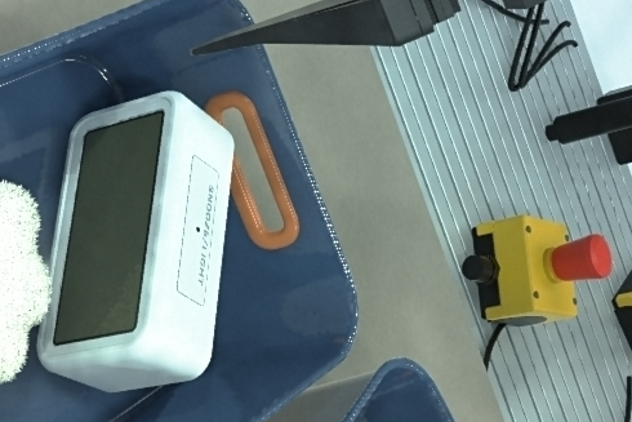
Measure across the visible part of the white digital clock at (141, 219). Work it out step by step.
Actual span ≈ 14.3 cm
Endpoints: (117, 392), (160, 93)
Apparent span = sqrt((160 - 117)^2 + (392 - 93)^2) = 302 px
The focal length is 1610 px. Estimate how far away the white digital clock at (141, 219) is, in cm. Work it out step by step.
Distance = focal length * actual span / apparent span = 1610 * 14.3 / 302 = 76.2 cm
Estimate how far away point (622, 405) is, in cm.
147.9
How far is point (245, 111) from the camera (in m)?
0.81
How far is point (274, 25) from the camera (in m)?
0.69
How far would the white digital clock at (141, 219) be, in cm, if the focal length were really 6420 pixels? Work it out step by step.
Distance = focal length * actual span / apparent span = 6420 * 14.3 / 302 = 304.0 cm
